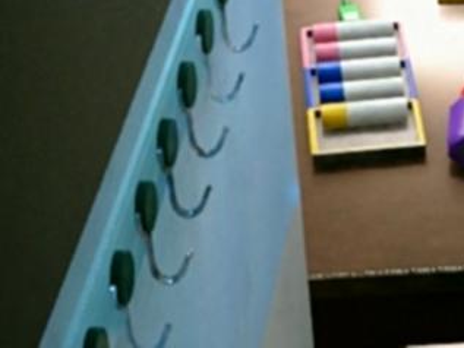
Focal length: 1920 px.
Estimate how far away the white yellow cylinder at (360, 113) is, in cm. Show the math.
True size: about 6.2 cm
Endpoints: (320, 117), (406, 109)
Size in the image = sqrt((406 - 320)^2 + (117 - 109)^2) = 86 px
Distance from the camera = focal length * true size / size in the image = 1920 * 6.2 / 86 = 138.4 cm
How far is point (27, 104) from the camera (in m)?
0.599
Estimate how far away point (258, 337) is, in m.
1.015
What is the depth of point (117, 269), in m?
0.693
